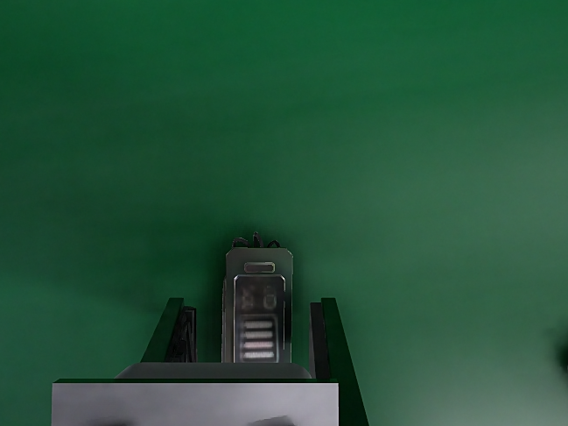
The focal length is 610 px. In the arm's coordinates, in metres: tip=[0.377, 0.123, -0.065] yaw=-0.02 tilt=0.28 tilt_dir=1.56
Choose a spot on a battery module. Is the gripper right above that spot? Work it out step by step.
Battery module: pixel (269, 269)
Spot straight below the gripper: (253, 327)
Offset right in the image ≈ 0.005 m
Offset up in the image ≈ 0.016 m
Image right, in the arm's axes = (cos(yaw), sin(yaw)) = (cos(-0.02), sin(-0.02)) = (1.000, -0.020)
Image up, in the arm's axes = (-sin(yaw), cos(yaw)) = (0.020, 1.000)
Move = offset right × image right + offset up × image up = 0.005 × (1.000, -0.020) + 0.016 × (0.020, 1.000) = (0.005, 0.016) m
New position = tip + move = (0.377, 0.123) + (0.005, 0.016) = (0.382, 0.139) m
Length of the move = √(0.005² + 0.016²) = 0.017 m
Lined up (within 0.02 m)? 0.017 < 0.02, so yes
